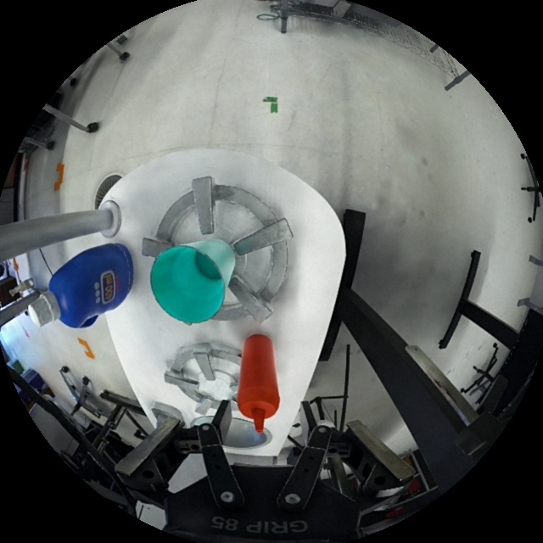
Question: Of the two, the surface at (120, 184) and the blue bottle at pixel (79, 298), which one is farther back?
Answer: surface at (120, 184)

Question: Find the depth of the red squeeze bottle at pixel (257, 366). I need it in metres. Round it. Leave out the unit.
Answer: 0.15

Question: Is the teal cup at pixel (199, 293) less than 0.3 metres from the camera?
Answer: yes

Question: The surface at (117, 331) is how far from the camera? I need it in metres. Round it. Leave out the unit.
Answer: 0.21

